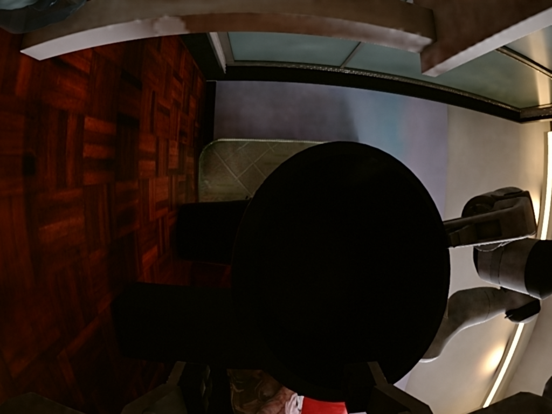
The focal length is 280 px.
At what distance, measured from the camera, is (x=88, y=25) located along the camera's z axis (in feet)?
0.73

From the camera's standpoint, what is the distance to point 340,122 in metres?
1.52

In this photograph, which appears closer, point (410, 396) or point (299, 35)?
point (410, 396)

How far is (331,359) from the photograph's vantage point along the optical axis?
0.29m

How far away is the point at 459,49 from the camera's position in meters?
0.21

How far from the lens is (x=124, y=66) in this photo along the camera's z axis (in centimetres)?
52.4

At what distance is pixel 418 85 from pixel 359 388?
1803mm

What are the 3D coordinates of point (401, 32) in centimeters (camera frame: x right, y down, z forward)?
(13.4, -18.7, 24.5)

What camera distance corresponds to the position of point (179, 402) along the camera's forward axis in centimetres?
9.1

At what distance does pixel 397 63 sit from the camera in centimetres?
125.3

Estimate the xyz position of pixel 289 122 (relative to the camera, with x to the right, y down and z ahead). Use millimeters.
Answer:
(72, -464, 1507)

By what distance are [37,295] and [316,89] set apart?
5.048 feet

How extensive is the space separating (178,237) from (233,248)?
86.7cm

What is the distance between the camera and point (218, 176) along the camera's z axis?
1.39 m

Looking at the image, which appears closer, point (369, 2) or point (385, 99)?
point (369, 2)

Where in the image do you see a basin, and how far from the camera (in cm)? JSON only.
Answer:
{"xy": [305, 295], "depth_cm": 34.3}

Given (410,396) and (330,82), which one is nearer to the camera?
(410,396)

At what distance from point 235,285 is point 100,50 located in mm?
509
